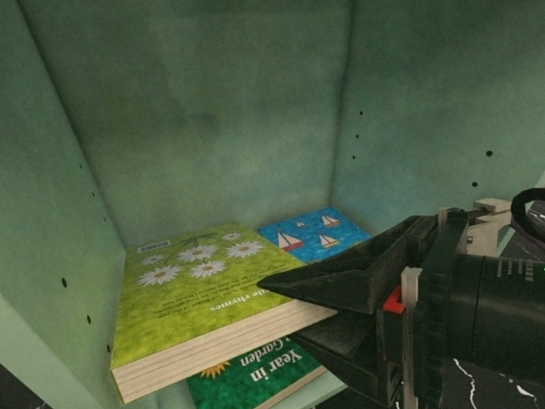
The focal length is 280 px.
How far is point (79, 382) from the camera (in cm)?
11.8
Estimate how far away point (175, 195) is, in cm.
34.5
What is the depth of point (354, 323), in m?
0.173
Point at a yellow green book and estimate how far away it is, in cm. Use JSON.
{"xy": [183, 299], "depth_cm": 18.3}
